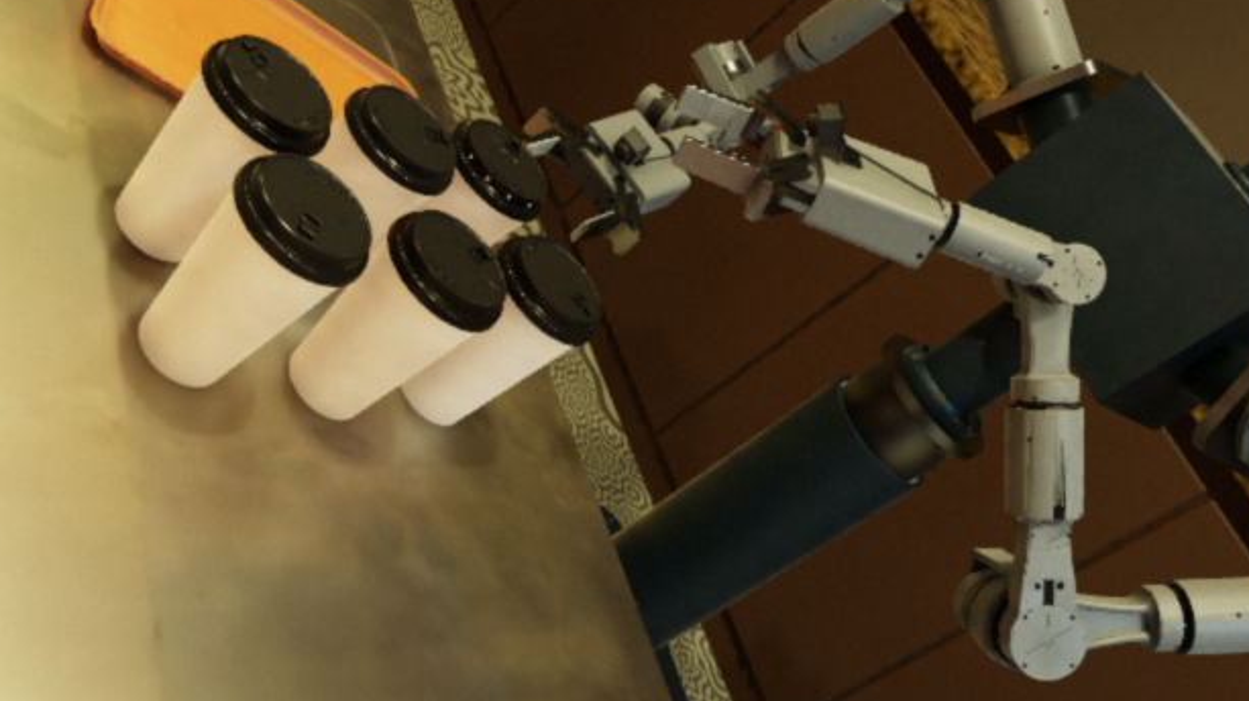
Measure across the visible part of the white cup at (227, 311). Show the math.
Physical span ≈ 6.7 cm
Endpoints: (179, 266), (263, 344)
Span in pixels = √((263 − 179)² + (344 − 266)²) = 115 px
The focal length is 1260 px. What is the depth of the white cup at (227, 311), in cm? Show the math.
Distance from the camera = focal length × physical span ÷ span in pixels = 1260 × 6.7 ÷ 115 = 73.4 cm
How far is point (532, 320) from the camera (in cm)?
84.7
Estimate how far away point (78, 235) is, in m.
0.790
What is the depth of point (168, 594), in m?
0.673
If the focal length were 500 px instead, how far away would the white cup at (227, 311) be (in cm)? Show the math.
Distance from the camera = focal length × physical span ÷ span in pixels = 500 × 6.7 ÷ 115 = 29.1 cm
